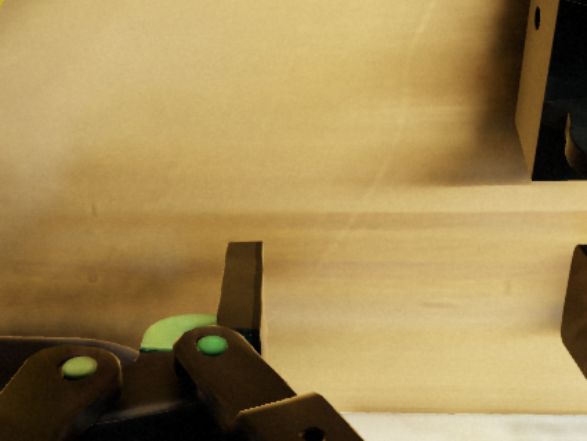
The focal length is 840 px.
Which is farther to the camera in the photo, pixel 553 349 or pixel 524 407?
pixel 524 407

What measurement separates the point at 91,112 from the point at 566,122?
0.446 feet

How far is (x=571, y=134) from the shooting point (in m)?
0.20

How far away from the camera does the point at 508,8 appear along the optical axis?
0.749 ft

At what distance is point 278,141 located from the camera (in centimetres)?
25.8

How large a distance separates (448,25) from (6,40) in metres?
0.12

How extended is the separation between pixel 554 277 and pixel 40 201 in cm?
17.5

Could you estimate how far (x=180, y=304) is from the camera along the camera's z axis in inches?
11.97

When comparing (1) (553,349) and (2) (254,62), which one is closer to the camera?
(2) (254,62)

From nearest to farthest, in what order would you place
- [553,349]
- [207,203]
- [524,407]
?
1. [207,203]
2. [553,349]
3. [524,407]

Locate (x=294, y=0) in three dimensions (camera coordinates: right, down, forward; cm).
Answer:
(0.0, -6.0, 22.8)

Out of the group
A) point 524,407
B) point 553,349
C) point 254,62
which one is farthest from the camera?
point 524,407

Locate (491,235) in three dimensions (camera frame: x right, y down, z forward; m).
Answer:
(0.065, 0.005, 0.279)

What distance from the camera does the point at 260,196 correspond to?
0.890ft

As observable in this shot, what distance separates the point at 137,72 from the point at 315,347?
5.05 inches

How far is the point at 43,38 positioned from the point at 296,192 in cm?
9.1

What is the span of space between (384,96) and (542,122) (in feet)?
0.16

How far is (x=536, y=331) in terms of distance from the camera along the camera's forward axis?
30.6 cm

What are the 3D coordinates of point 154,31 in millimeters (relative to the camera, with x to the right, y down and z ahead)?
(-39, -54, 235)

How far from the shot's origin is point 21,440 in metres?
0.10

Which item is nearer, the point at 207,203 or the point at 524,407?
the point at 207,203

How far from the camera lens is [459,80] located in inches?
9.55

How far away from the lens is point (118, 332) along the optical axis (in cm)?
31.5
